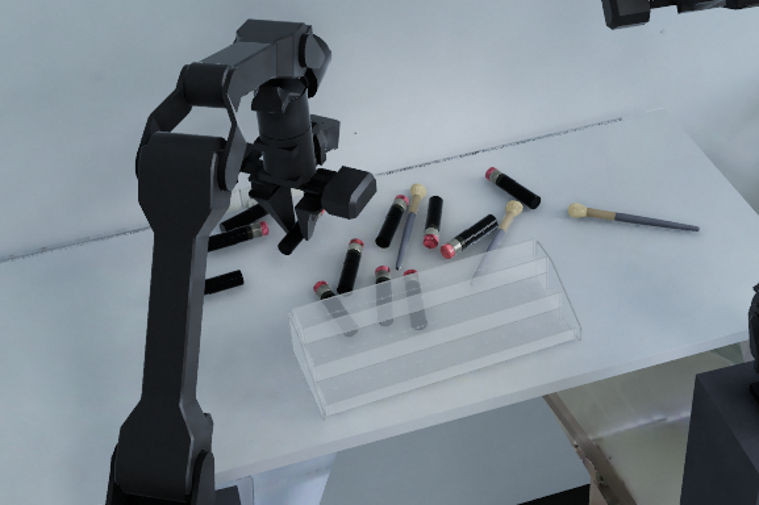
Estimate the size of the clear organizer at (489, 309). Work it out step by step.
True span: about 29.8 cm
Edges: (300, 366), (563, 285)
Span in the image = sqrt((563 - 300)^2 + (366 - 285)^2) = 275 px
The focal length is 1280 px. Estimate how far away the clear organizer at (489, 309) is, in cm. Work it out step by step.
Distance from the camera = focal length * true span / span in the image = 1280 * 29.8 / 275 = 138.7 cm
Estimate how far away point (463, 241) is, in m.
1.48
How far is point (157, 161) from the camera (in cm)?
109.4
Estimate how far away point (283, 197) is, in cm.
145.1
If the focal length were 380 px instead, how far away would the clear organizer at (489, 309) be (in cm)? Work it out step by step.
Distance from the camera = focal length * true span / span in the image = 380 * 29.8 / 275 = 41.2 cm
